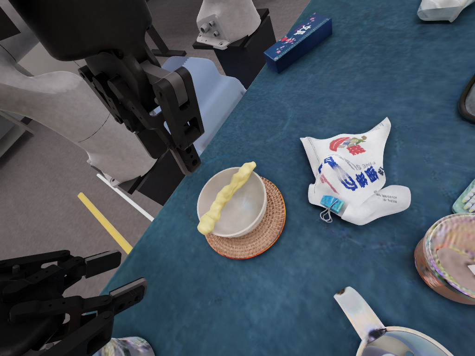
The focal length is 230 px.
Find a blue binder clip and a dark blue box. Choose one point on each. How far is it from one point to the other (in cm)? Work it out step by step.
Blue binder clip: at (331, 205), depth ≈ 32.6 cm
Dark blue box: at (285, 51), depth ≈ 52.8 cm
Difference in the image plane ≈ 32.9 cm
Depth difference = 52.8 − 32.6 = 20.2 cm
Distance = √(difference in the image plane² + depth difference²) = √(32.9² + 20.2²) = 38.6 cm
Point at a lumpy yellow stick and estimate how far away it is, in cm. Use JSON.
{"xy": [237, 177], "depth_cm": 35.4}
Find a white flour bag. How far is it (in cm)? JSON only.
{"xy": [360, 178], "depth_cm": 32.2}
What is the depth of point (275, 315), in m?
0.319
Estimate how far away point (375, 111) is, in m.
0.412
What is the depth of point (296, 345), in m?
0.294
